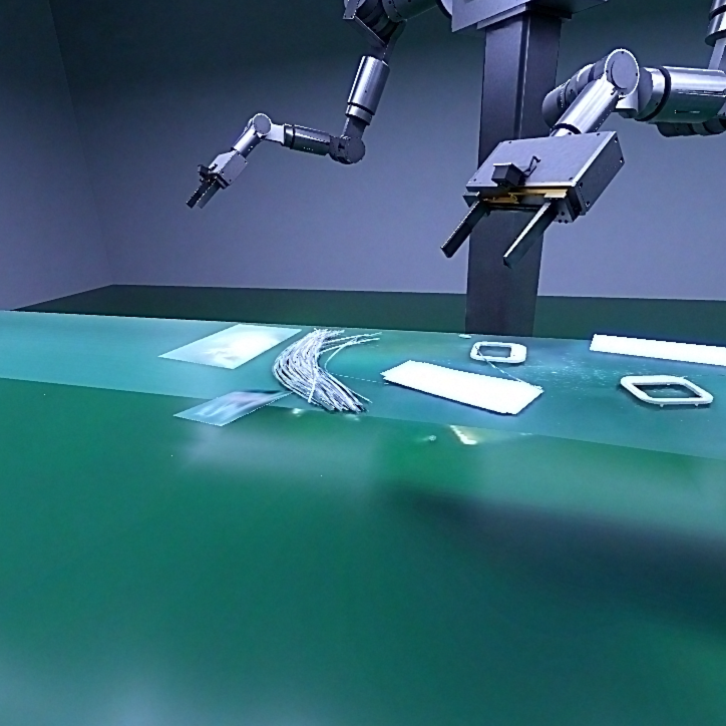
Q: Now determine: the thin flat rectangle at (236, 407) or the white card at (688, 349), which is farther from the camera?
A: The white card
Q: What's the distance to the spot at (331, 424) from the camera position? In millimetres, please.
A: 608 mm
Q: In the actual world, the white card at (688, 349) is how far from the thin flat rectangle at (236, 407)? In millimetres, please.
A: 769 mm
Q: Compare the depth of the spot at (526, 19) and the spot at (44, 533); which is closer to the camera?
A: The spot at (44, 533)
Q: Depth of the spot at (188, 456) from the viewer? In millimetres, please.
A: 542 mm
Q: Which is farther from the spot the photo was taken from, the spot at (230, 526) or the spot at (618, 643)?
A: The spot at (230, 526)
